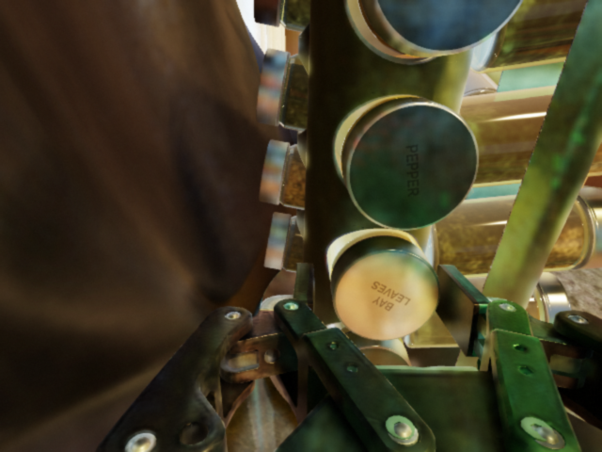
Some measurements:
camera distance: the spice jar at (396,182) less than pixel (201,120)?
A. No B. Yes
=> B
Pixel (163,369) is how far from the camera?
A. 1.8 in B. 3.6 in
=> B
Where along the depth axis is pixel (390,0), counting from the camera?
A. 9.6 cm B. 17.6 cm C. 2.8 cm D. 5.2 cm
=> A
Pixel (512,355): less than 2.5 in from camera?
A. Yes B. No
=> B
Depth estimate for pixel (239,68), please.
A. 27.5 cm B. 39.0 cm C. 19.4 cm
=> B
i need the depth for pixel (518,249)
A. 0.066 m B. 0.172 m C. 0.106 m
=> B
